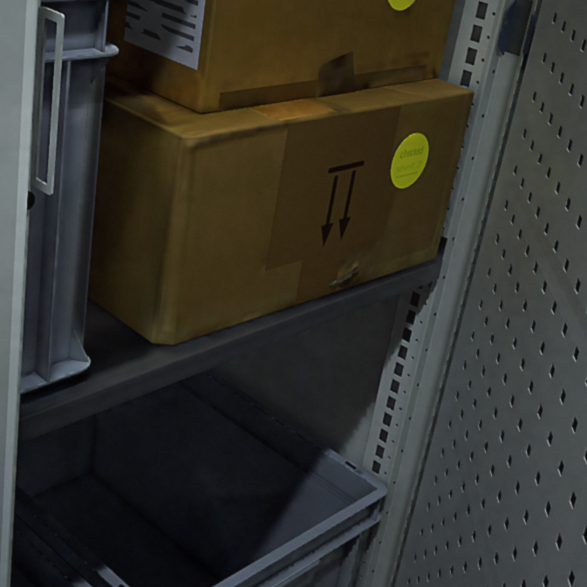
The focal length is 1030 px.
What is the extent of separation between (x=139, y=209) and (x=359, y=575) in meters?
0.742

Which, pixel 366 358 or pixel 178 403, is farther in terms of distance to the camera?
pixel 178 403

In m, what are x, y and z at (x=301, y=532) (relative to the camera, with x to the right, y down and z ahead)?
(0.011, 0.335, 1.468)

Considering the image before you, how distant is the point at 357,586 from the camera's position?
1449mm

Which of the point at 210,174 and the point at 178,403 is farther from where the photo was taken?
the point at 178,403

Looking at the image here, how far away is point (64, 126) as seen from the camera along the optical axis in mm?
731

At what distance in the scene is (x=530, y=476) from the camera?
33.41 inches

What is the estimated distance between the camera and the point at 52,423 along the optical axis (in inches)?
32.80

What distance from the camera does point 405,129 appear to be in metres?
1.058

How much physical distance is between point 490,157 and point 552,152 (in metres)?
0.252

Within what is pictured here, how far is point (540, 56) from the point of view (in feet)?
3.284

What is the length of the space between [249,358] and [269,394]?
61mm

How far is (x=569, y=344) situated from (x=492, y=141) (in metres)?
0.415

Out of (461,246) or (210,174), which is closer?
(210,174)

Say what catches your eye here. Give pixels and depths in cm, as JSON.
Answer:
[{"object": "carton", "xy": [189, 263], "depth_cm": 90.7}]

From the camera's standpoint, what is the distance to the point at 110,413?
5.648ft

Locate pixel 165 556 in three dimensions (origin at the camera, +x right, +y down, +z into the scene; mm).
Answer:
(-203, 415, 1646)

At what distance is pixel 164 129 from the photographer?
2.807ft
